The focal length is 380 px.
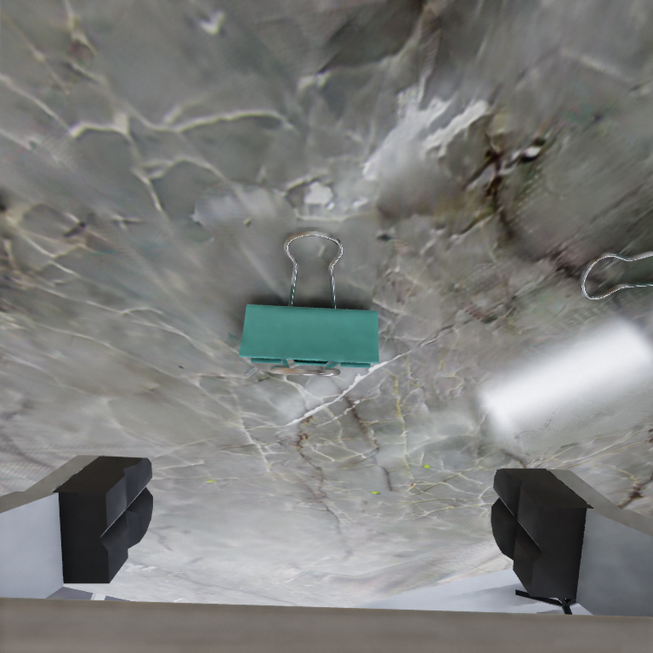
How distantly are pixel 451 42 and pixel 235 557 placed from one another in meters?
0.383

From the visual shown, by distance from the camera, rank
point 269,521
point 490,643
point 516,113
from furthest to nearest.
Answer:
point 269,521
point 516,113
point 490,643

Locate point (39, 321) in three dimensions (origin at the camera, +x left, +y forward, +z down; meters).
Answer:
(0.117, 0.153, -0.002)

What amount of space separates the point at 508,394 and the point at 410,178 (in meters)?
0.116

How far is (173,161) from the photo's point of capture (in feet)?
0.359

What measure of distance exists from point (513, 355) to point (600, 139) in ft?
0.277

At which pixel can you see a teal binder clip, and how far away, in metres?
[274,345], 0.132 metres

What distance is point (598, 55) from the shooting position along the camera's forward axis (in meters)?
0.090

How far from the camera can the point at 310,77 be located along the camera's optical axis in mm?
95

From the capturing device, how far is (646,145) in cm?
10.3

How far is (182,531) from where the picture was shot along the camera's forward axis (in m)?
0.298

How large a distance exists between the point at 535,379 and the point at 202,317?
0.478 feet

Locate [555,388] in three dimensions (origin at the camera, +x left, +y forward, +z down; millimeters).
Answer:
(-104, 171, 28)

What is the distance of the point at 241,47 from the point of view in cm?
9.1

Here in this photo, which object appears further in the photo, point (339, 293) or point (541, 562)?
point (339, 293)

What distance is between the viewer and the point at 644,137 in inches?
4.00

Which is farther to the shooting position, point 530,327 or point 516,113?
point 530,327

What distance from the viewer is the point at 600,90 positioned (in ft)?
0.311
